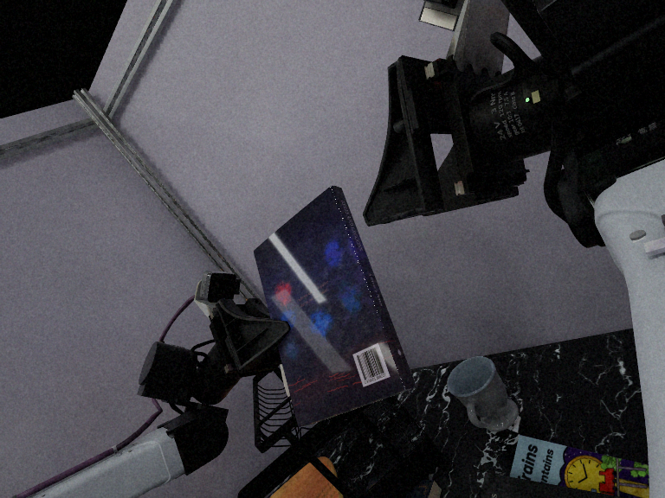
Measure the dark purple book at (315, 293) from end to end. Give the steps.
True span ~ 21.6 cm
Edge pixels: (288, 221), (358, 407)
Span in the image = sqrt((358 - 288)**2 + (407 - 221)**2) = 199 px
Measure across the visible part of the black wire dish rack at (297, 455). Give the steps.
True span ~ 31.6 cm
Edge pixels: (254, 436), (447, 461)
Span in the image = sqrt((447 - 254)**2 + (461 - 436)**2) = 195 px
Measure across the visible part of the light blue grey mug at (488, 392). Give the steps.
True span ~ 7.2 cm
Edge pixels: (465, 405), (503, 384)
Span in the image = sqrt((503 - 465)**2 + (405 - 384)**2) = 43 px
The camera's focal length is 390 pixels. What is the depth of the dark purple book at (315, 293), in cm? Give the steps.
Distance from the camera = focal length * true span / span in the image = 390 * 21.6 / 199 = 42.3 cm
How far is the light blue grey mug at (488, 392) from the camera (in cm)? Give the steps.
Distance from the camera = focal length * true span / span in the image = 390 * 7.2 / 43 = 65.3 cm
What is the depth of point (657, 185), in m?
0.134
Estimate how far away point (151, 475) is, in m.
0.461
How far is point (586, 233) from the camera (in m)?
0.191
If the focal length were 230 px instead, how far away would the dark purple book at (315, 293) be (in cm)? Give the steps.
Distance from the camera = focal length * true span / span in the image = 230 * 21.6 / 199 = 25.0 cm
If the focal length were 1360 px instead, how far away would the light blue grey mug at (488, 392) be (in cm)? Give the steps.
Distance from the camera = focal length * true span / span in the image = 1360 * 7.2 / 43 = 227.7 cm
